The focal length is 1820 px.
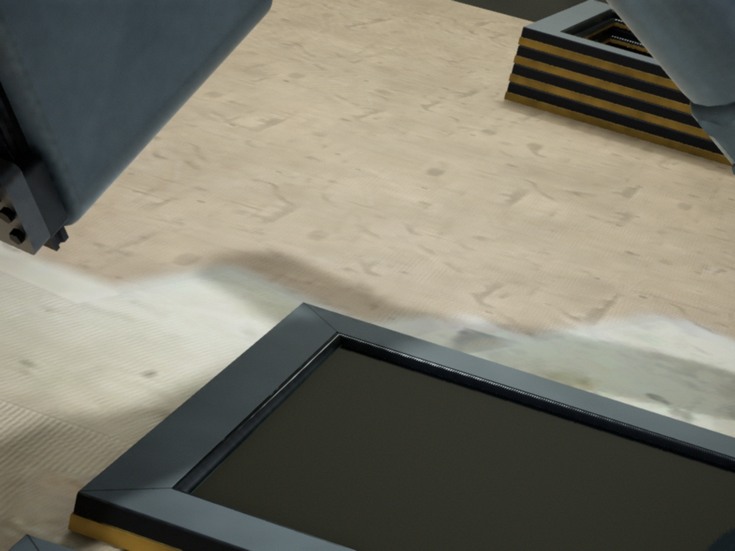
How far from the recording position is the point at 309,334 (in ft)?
2.217

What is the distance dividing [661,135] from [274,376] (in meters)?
0.620

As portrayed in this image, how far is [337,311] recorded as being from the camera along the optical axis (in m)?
0.747

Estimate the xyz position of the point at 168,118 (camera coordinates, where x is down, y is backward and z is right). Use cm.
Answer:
(-4.0, -46.2, -5.1)

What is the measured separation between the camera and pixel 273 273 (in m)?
0.774

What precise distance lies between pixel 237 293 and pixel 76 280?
67 millimetres

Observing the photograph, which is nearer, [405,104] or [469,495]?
[469,495]

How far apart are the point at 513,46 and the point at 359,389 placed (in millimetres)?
816

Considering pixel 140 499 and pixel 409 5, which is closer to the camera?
pixel 140 499

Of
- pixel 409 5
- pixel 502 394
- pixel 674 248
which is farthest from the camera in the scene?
pixel 409 5

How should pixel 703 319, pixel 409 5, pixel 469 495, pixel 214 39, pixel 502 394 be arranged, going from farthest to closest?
1. pixel 409 5
2. pixel 703 319
3. pixel 502 394
4. pixel 469 495
5. pixel 214 39

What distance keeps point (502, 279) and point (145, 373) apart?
24.6 cm

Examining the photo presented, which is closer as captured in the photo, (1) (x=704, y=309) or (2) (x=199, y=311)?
(2) (x=199, y=311)

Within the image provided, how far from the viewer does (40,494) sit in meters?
0.536

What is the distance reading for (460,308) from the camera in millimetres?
787

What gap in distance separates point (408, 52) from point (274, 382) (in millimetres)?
709

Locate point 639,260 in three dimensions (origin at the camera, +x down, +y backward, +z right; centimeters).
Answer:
(-0.7, -92.2, 13.8)

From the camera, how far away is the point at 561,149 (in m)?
1.120

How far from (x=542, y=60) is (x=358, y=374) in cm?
59.0

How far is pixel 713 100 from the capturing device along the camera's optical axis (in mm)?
627

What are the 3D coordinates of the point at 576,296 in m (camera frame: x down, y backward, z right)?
(0.010, -0.840, 0.096)

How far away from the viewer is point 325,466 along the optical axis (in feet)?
1.888

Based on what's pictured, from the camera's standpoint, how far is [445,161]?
102.5 centimetres
